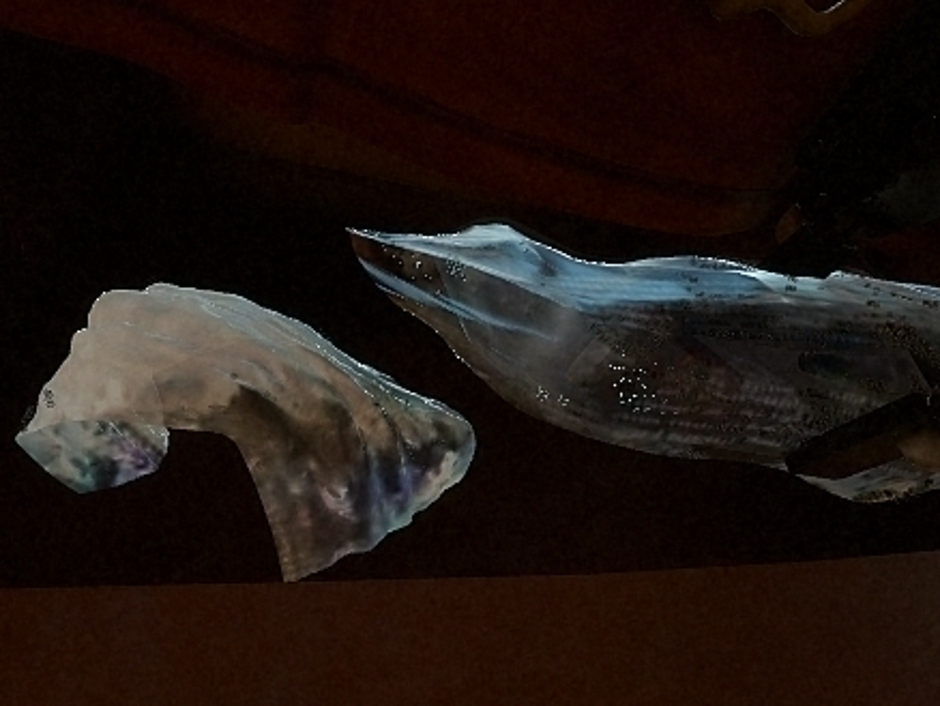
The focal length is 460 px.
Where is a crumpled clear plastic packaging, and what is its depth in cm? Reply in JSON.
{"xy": [672, 318], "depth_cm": 14.0}
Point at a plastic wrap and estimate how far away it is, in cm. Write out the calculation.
Location: (391, 443)
Opposite edges: (68, 355), (426, 508)
Size in the image = √((426 − 68)² + (508 − 355)²) = 389 px
Physical size ≈ 11.3 cm
Depth = focal length × physical size ÷ size in the image = 460 × 11.3 ÷ 389 = 13.4 cm
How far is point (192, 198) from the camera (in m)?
0.261
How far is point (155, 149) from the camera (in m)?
0.281
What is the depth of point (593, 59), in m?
0.126
